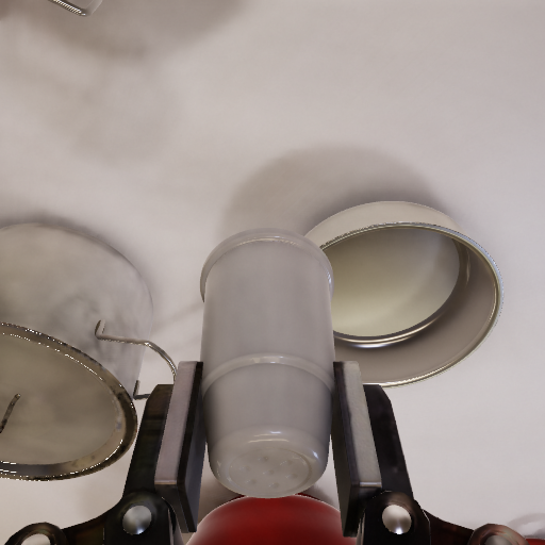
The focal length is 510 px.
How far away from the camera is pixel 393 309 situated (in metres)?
0.253

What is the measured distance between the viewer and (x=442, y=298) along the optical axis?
0.249 metres

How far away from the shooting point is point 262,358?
12.1 centimetres

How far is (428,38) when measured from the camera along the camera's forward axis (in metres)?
0.176

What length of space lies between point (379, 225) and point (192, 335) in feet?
0.402

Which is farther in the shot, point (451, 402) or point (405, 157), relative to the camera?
point (451, 402)

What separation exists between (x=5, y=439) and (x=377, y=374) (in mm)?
169

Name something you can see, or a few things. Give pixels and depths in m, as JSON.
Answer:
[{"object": "grey shaker", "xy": [266, 349], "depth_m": 0.122}]

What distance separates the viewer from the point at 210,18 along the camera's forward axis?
0.171 metres

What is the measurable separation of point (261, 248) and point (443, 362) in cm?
13.4

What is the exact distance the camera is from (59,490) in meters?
0.362

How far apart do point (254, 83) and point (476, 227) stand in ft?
0.379

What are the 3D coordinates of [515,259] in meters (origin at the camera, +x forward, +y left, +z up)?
(0.236, -0.113, 0.006)

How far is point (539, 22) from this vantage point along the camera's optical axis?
0.567 ft

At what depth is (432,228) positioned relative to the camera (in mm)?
192

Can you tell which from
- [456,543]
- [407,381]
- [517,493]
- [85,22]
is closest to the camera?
[456,543]

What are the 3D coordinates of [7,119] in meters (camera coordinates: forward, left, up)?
(0.193, 0.101, 0.058)

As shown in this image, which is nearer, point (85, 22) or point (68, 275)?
point (85, 22)
